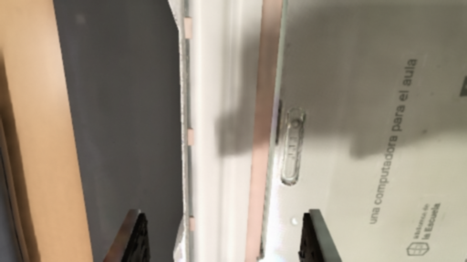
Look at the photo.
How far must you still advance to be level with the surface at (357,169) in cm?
6.2 cm.
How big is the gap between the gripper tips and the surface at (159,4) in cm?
12.5 cm.
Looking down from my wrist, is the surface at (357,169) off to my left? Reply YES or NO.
NO.
